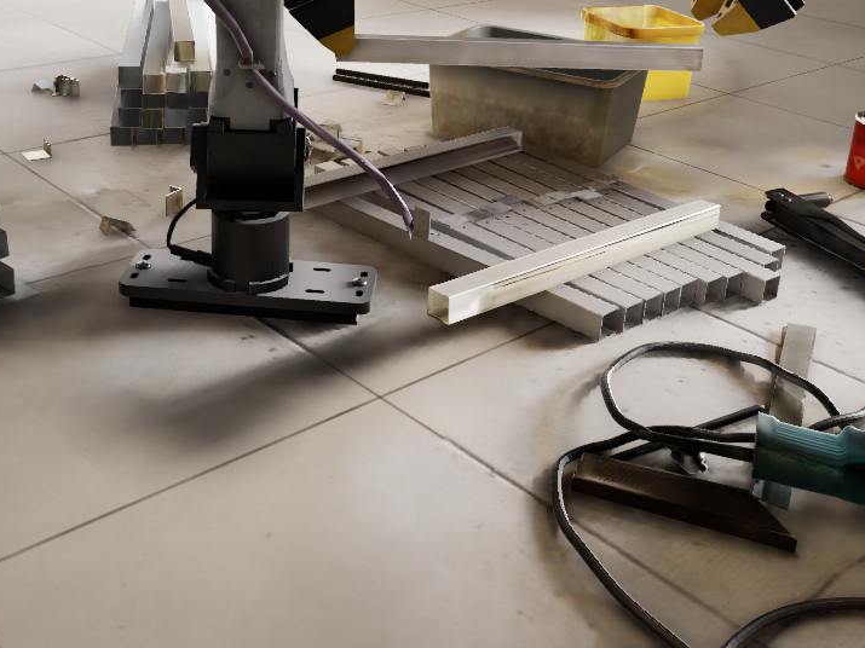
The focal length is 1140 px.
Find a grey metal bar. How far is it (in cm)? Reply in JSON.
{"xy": [610, 276], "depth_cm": 95.0}
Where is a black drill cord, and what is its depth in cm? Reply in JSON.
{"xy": [750, 437], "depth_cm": 74.7}
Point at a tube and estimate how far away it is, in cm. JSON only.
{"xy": [505, 56], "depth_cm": 106.3}
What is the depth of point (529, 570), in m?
0.636
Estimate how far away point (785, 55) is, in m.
1.827
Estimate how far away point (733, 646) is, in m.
0.569
